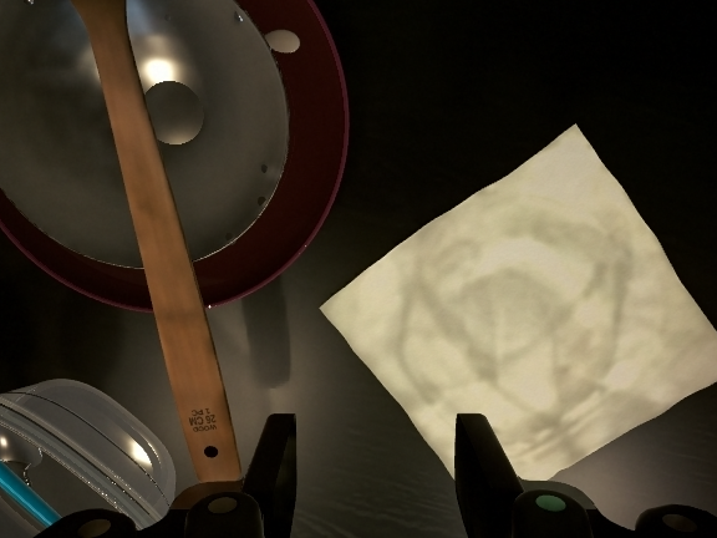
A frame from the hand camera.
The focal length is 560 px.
please estimate depth for the white napkin located at (x=568, y=360)
(Unit: inches)
12.0 inches

Compare the depth of the wooden spoon located at (x=172, y=316) and the spot at (x=712, y=302); which is closer to the camera?
The wooden spoon located at (x=172, y=316)

How far off is the spot at (x=268, y=186) from whoever took this picture, in inches?
9.7 inches

How far does the pumpkin seed located at (x=276, y=42) lie from the point of view of this shot, in inches?
10.5 inches

Give an estimate of the distance between the wooden spoon located at (x=172, y=316) and the pumpkin seed located at (x=276, y=42). (Unit: inches)
5.4 inches

